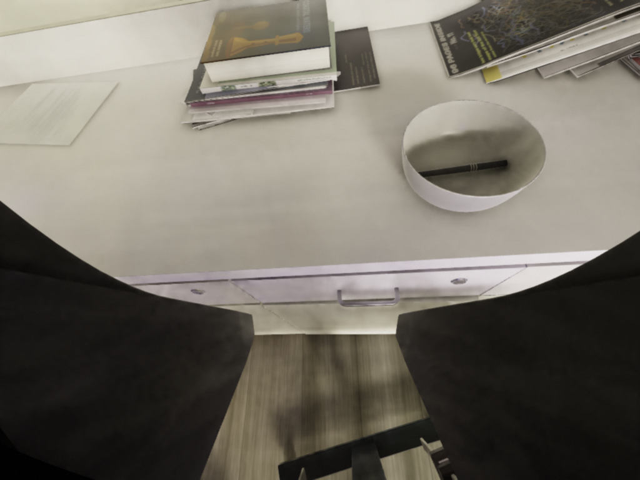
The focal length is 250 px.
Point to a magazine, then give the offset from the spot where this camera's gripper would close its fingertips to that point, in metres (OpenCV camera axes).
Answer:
(277, 102), offset (-0.082, -0.296, 0.373)

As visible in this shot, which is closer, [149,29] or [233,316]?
[233,316]

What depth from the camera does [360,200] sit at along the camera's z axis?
15.35 inches

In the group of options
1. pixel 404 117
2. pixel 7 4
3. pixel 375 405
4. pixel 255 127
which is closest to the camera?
pixel 404 117

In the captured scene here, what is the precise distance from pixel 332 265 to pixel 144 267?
0.287 meters

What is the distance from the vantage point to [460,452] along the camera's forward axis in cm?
6.3

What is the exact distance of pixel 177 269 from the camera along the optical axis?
14.82 inches

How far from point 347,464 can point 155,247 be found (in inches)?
37.14

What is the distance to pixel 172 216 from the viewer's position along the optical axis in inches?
16.62

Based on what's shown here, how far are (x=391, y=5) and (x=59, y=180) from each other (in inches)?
30.62

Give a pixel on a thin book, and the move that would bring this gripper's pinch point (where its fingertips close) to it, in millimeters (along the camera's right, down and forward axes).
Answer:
(226,86), offset (-181, -329, 377)

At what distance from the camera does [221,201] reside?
1.389 ft

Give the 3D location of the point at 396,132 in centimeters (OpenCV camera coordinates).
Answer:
(13.4, -18.8, 44.3)

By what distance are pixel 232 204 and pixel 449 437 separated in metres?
0.409

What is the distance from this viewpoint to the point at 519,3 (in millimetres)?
491

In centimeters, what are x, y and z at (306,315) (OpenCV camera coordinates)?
(-3.5, 19.8, 66.1)

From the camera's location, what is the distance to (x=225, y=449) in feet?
3.226

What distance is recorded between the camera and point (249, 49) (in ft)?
1.519

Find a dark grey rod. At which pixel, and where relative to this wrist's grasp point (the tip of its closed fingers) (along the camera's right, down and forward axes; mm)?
[450,171], offset (185, -134, 256)

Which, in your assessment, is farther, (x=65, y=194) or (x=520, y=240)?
(x=65, y=194)
